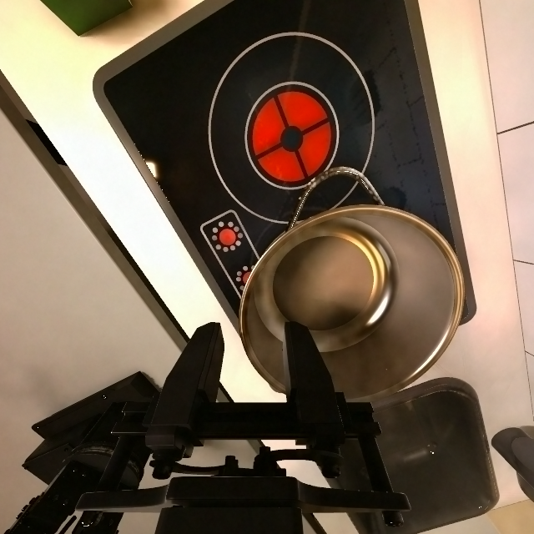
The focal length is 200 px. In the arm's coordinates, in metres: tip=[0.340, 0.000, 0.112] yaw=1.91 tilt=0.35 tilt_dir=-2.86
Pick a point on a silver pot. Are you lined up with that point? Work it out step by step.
Silver pot: pixel (369, 296)
Going straight down, the gripper lands at: (255, 301)
Error right in the image ≈ 0.091 m
Error up in the image ≈ 0.000 m
Image right, in the arm's axes = (cos(yaw), sin(yaw)) = (cos(1.91), sin(1.91)) = (-0.333, 0.943)
Image up, in the arm's axes = (-sin(yaw), cos(yaw)) = (-0.943, -0.333)
Move = error right * image right + error up * image up = 0.091 * (-0.333, 0.943) + 0.000 * (-0.943, -0.333) = (-0.030, 0.086) m
New position = tip + move = (0.340, 0.000) + (-0.030, 0.086) = (0.310, 0.086) m
Distance to move = sqrt((-0.030)^2 + 0.086^2) = 0.091 m
Lined up (within 0.02 m)? 0.091 >= 0.02, so no
